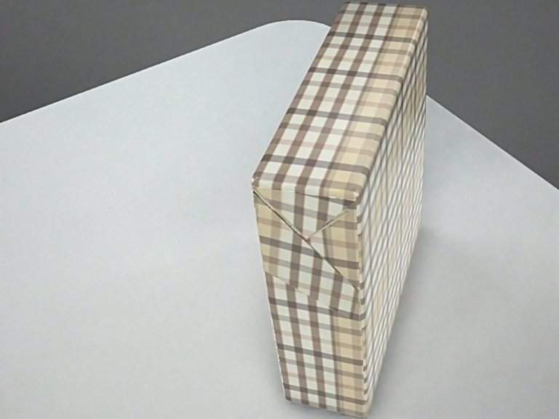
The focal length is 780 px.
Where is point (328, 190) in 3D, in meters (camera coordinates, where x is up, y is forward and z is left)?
(0.005, 0.200, -0.013)

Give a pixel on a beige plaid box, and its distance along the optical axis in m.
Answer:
(351, 103), 0.227 m

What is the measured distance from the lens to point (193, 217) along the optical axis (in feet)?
1.152

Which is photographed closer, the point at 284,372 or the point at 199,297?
the point at 284,372

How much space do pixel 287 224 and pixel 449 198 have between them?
150mm

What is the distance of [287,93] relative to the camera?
0.417 m

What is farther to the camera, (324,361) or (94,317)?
(94,317)

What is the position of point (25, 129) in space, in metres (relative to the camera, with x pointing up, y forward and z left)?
(0.042, 0.415, 0.134)

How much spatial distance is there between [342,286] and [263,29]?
0.282 m

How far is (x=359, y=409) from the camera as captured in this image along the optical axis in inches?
10.31

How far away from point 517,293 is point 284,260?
12.1 centimetres

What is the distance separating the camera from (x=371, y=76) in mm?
236

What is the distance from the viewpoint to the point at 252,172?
370 mm

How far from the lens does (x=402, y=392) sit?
273mm

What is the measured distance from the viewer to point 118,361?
29.5cm

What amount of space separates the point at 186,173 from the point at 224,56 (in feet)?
0.345

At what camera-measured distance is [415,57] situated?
0.253 m

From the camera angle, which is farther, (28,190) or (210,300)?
(28,190)
